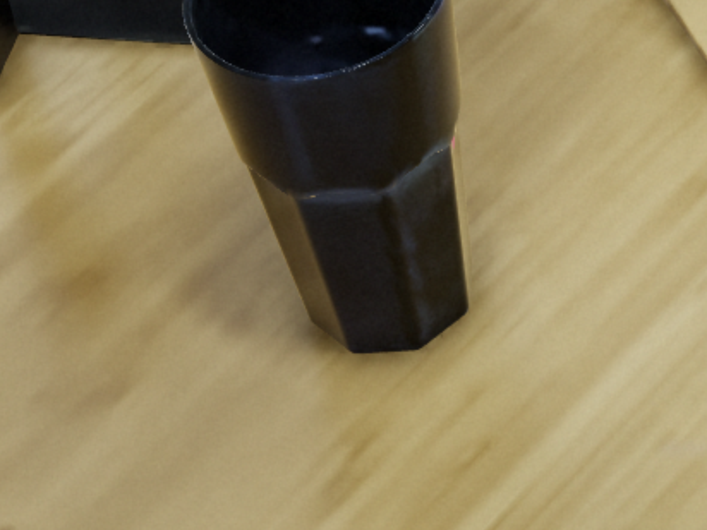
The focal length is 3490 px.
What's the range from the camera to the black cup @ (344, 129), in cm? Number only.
98.0

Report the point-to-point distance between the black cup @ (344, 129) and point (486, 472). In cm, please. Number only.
11.8

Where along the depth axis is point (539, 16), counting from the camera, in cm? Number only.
115.7

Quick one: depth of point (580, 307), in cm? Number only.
106.6

